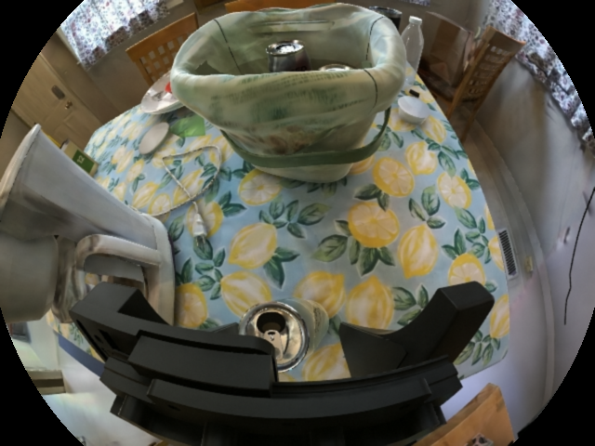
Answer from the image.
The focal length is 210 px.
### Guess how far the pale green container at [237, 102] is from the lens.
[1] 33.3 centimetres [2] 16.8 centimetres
2

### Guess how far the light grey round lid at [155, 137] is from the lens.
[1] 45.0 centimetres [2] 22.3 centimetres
1

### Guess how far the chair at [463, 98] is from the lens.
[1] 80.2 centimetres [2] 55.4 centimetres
1

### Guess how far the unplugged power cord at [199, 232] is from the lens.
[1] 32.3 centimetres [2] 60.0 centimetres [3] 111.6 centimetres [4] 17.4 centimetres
1

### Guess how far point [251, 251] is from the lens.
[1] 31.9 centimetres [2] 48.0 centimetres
1

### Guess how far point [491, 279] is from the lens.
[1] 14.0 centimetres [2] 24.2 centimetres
2

